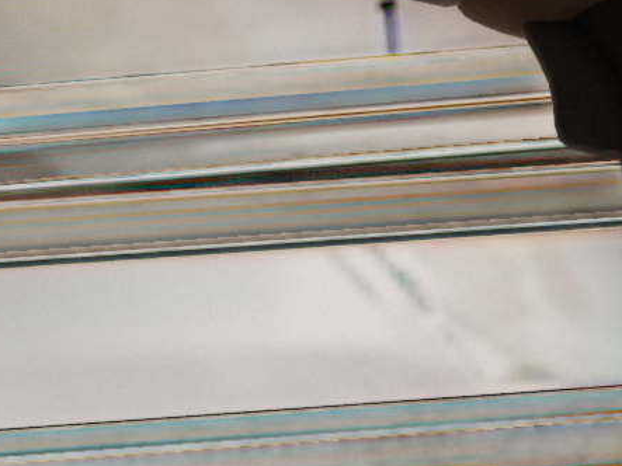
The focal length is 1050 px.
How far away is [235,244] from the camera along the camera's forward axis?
0.957 ft

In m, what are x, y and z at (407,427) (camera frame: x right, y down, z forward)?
(0.026, 0.053, 0.285)

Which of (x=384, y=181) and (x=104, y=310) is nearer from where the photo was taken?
(x=104, y=310)

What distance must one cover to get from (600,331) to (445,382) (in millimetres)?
41

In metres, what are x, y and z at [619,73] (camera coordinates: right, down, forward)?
(0.071, -0.037, 0.243)

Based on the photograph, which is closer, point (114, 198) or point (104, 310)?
point (104, 310)

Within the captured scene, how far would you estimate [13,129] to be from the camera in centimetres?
30.0

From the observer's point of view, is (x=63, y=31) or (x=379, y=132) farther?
(x=379, y=132)

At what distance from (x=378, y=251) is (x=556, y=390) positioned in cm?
5.6

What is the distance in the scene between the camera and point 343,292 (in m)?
0.267

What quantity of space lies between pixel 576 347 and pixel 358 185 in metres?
0.075

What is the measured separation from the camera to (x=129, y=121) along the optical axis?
0.301 meters

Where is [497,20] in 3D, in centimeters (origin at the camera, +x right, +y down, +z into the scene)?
(4.5, -5.2, 25.5)

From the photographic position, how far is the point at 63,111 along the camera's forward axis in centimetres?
30.0

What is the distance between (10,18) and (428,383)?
14.6 centimetres

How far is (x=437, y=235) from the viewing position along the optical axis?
295mm

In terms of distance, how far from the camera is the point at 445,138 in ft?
0.986

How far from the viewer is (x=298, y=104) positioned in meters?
0.302

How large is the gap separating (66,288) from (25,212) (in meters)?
0.040

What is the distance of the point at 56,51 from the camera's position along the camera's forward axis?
10.97 inches
